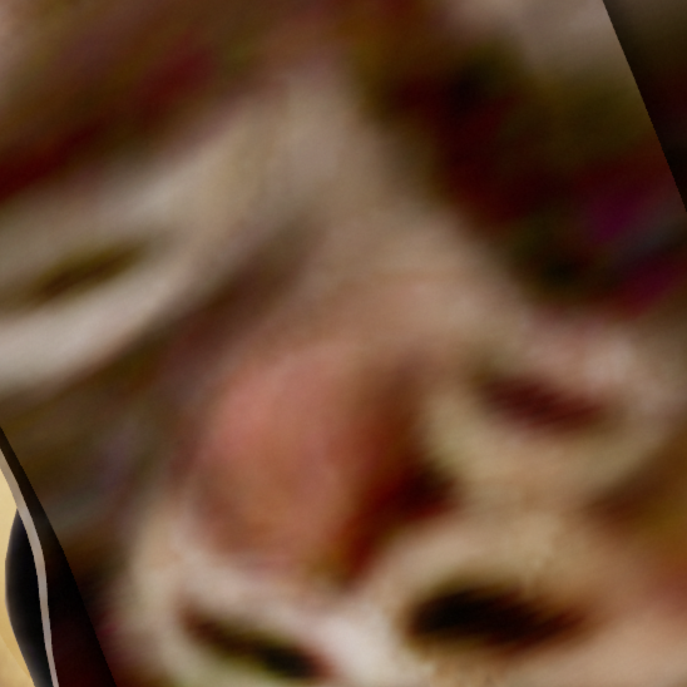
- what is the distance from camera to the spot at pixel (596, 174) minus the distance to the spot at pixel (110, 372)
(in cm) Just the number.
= -3.5
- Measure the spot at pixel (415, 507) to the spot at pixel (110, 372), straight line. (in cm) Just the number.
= 5.0
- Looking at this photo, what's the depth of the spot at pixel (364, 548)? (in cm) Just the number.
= 16.2
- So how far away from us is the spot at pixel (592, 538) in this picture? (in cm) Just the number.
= 15.5
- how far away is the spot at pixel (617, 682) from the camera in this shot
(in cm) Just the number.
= 15.8
